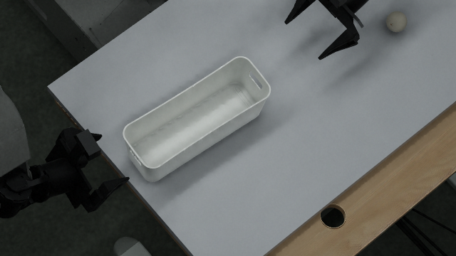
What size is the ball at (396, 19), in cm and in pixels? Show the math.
True size ≈ 3.9 cm
Edges: (396, 11), (396, 32)
Apparent size = 32 - 11 = 21 px
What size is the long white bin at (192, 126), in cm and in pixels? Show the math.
True size ≈ 28.3 cm
Edges: (131, 160), (262, 75)
Apparent size = √((262 - 131)² + (160 - 75)²) = 156 px
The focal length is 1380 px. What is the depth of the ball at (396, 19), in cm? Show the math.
Distance from the camera = focal length × true size / apparent size = 1380 × 3.9 / 21 = 256.3 cm
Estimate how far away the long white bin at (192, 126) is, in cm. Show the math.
Distance from the camera = focal length × true size / apparent size = 1380 × 28.3 / 156 = 250.3 cm
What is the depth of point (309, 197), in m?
2.495
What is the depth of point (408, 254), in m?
3.121
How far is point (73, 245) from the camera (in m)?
3.064
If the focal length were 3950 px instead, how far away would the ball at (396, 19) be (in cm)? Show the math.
Distance from the camera = focal length × true size / apparent size = 3950 × 3.9 / 21 = 733.6 cm
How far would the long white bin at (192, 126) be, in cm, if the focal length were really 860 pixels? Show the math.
Distance from the camera = focal length × true size / apparent size = 860 × 28.3 / 156 = 156.0 cm
